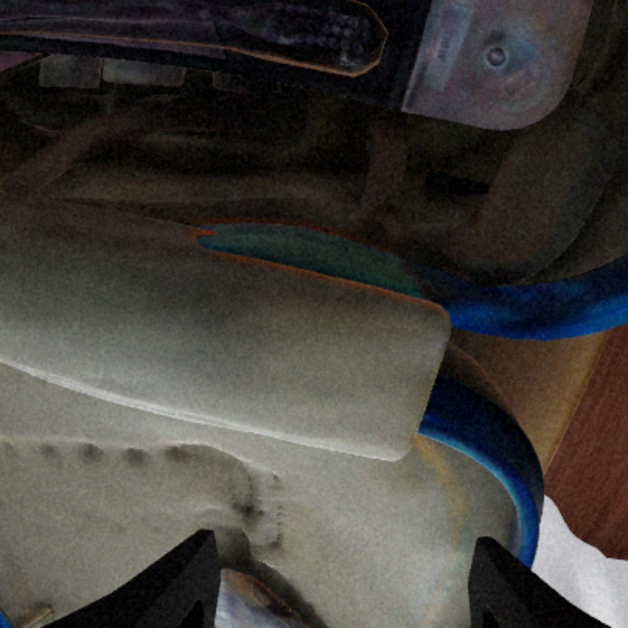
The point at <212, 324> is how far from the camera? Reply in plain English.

The camera is 0.116 meters from the point at <212, 324>.

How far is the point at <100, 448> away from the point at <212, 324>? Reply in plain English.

Around 0.167 meters.

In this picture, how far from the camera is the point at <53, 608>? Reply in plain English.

The camera is 0.317 meters from the point at <53, 608>.

